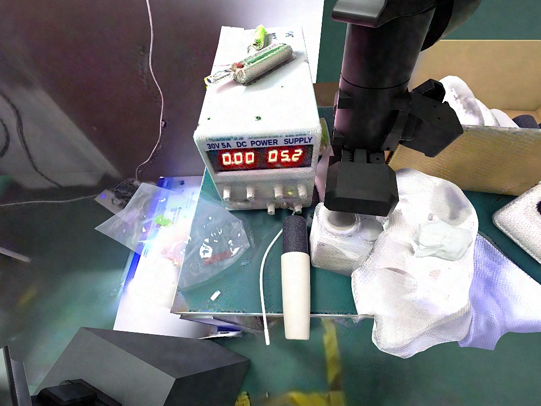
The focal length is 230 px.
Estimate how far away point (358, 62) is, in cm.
17.4
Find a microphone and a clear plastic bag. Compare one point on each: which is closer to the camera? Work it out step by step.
Microphone: pixel (299, 310), depth ≈ 23.8 cm
Clear plastic bag: pixel (208, 249), depth ≈ 29.2 cm
Comparison: 23.8 < 29.2
Answer: microphone
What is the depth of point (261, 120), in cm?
22.4
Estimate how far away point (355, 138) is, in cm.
22.3
